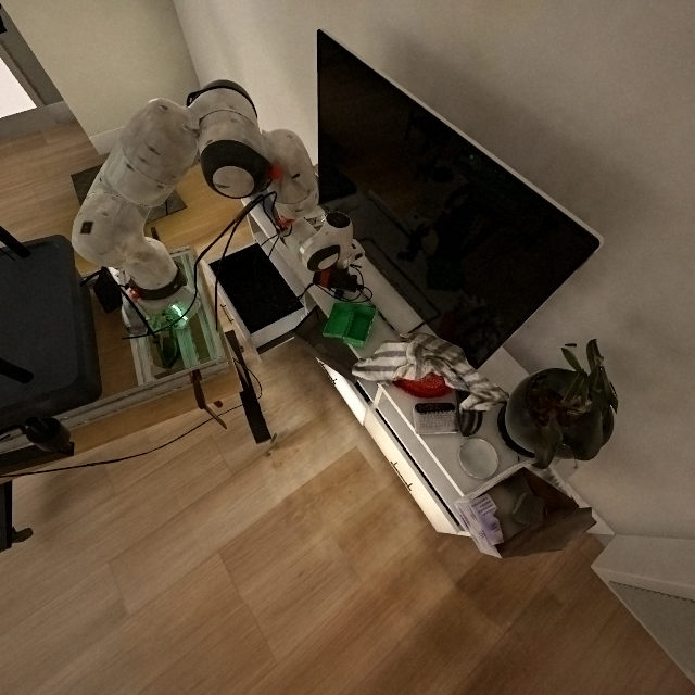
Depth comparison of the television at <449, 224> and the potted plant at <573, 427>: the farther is the television.
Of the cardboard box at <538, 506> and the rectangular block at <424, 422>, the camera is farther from the rectangular block.
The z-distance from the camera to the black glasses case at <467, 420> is 1.00 meters.
